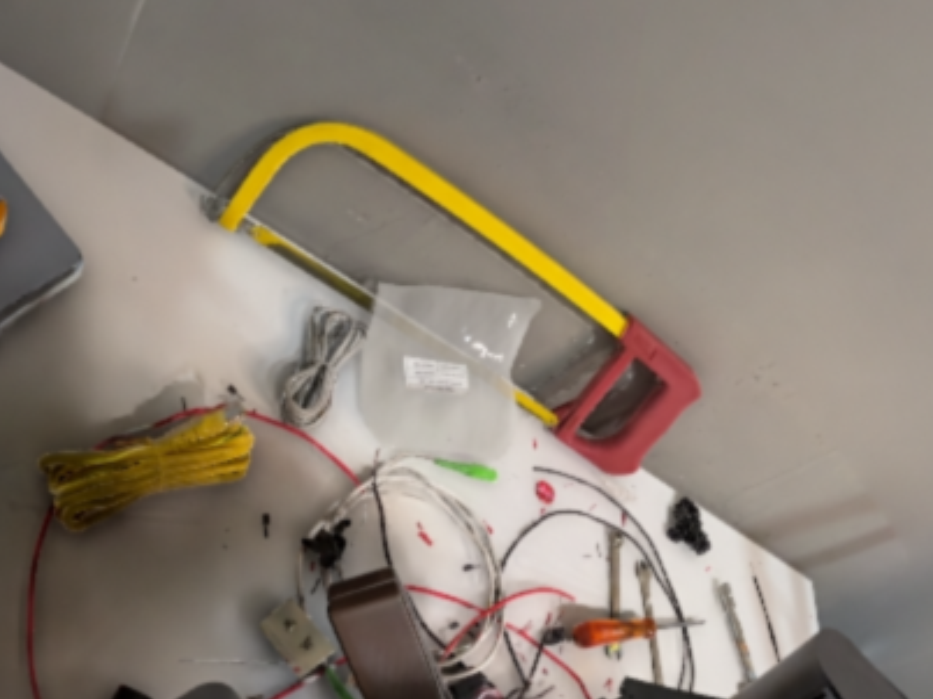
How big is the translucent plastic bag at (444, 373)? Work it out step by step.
True size ~ 13.4 cm
Edge pixels: (434, 450), (456, 288)
Size in the image = sqrt((456 - 434)**2 + (450 - 288)**2) = 163 px
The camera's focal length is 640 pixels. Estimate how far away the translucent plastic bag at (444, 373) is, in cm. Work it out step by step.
Distance from the camera = focal length * true size / size in the image = 640 * 13.4 / 163 = 52.6 cm
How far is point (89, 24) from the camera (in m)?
0.338
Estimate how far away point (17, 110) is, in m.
0.346
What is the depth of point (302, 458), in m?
0.403
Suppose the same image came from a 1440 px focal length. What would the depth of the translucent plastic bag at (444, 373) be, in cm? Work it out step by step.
Distance from the camera = focal length * true size / size in the image = 1440 * 13.4 / 163 = 118.4 cm
